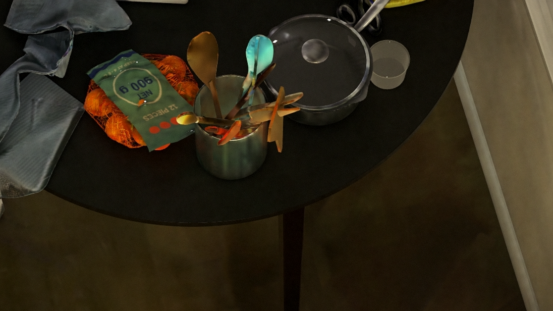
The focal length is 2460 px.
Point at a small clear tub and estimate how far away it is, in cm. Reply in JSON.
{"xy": [393, 69], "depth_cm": 453.7}
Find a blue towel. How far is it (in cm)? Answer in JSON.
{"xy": [11, 123], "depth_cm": 450.2}
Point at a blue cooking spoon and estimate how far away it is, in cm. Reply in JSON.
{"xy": [266, 54], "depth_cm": 435.1}
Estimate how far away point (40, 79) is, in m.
4.581
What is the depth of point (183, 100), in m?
4.496
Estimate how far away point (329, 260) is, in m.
5.232
